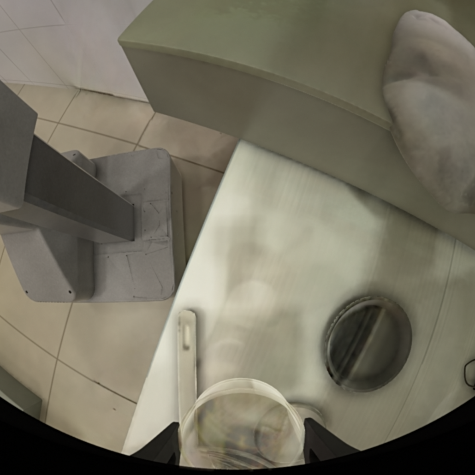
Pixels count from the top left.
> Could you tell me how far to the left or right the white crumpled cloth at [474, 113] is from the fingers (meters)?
Something like 0.142 meters right.
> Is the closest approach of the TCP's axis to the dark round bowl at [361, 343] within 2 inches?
Nope.
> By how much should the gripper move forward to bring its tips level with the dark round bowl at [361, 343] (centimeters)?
Something like 11.7 centimeters.
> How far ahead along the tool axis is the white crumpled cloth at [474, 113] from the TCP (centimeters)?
Around 2.8 centimeters forward.
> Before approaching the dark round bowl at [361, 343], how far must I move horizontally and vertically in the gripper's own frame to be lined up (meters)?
The gripper should go 0.110 meters right and 0.020 meters down.
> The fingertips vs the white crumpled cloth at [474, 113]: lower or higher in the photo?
In the photo, the fingertips appear lower than the white crumpled cloth at [474, 113].
